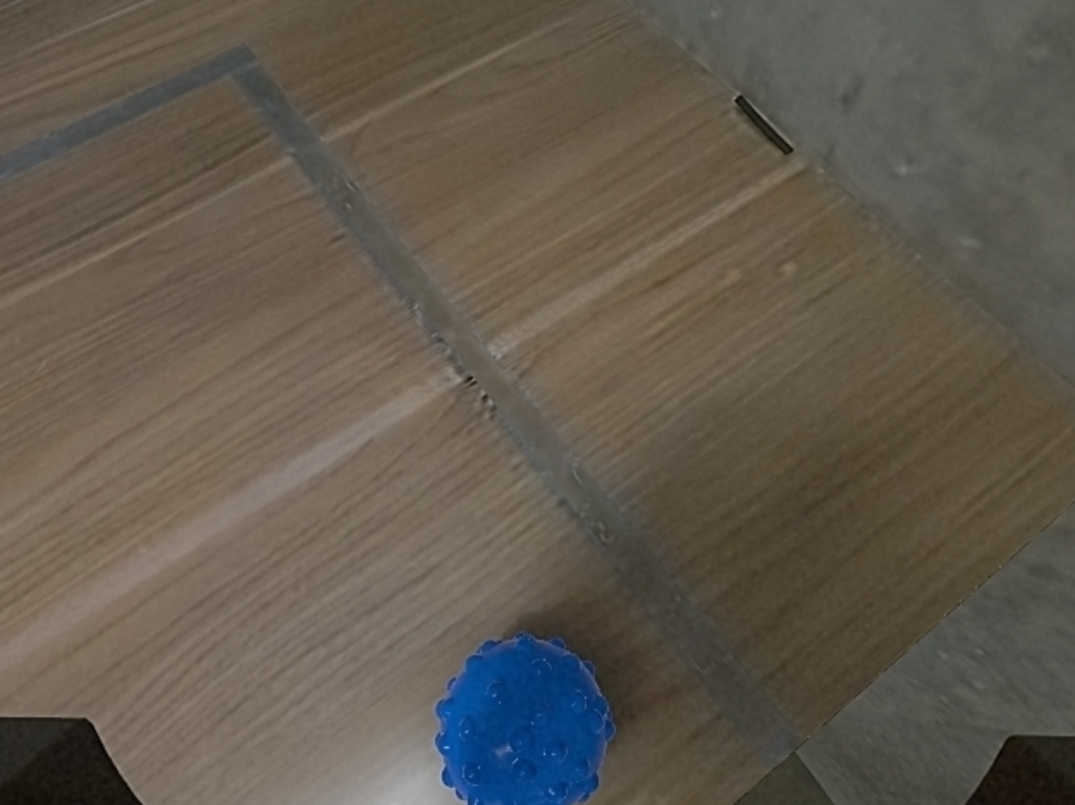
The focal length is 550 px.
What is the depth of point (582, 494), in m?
0.25
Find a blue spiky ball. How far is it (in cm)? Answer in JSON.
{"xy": [497, 725], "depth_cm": 17.0}
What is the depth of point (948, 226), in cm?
27.6
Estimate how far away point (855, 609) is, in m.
0.23
